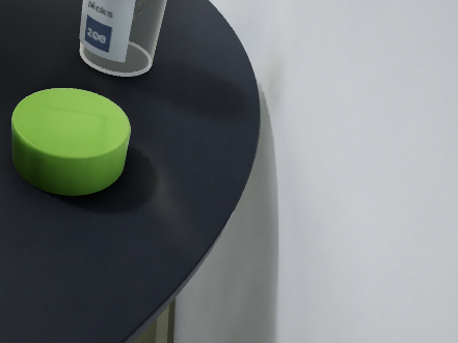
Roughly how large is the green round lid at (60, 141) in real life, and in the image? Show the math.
Real size ≈ 4.7 cm
Endpoints: (12, 141), (128, 141)
Size in pixels = 128 - 12 = 116 px
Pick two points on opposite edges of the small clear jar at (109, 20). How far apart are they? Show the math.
Real size ≈ 4.5 cm
Endpoints: (81, 18), (160, 26)
Size in pixels = √((160 - 81)² + (26 - 18)²) = 79 px
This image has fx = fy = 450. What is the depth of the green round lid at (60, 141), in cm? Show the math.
Distance from the camera = focal length · real size / size in pixels = 450 · 4.7 / 116 = 18.2 cm
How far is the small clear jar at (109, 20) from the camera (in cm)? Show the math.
Distance from the camera = focal length · real size / size in pixels = 450 · 4.5 / 79 = 25.6 cm
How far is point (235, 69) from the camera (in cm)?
31.9
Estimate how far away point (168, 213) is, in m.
0.200
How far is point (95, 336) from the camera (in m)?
0.150
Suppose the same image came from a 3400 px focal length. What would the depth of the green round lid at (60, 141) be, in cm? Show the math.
Distance from the camera = focal length · real size / size in pixels = 3400 · 4.7 / 116 = 137.8 cm
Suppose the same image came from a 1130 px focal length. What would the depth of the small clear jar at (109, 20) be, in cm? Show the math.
Distance from the camera = focal length · real size / size in pixels = 1130 · 4.5 / 79 = 64.4 cm
